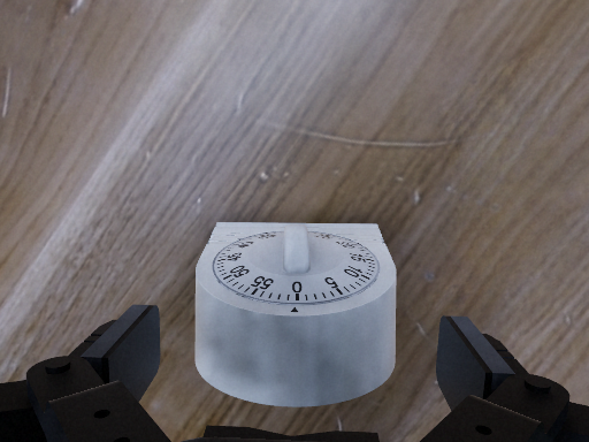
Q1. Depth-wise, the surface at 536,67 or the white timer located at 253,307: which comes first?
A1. white timer located at 253,307

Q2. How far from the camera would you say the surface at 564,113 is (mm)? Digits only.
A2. 224

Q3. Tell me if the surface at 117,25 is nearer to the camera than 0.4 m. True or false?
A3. True

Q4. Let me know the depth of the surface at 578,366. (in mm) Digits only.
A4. 245

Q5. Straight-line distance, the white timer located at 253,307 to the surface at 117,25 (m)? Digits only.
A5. 0.150

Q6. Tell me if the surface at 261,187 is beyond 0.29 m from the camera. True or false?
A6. False

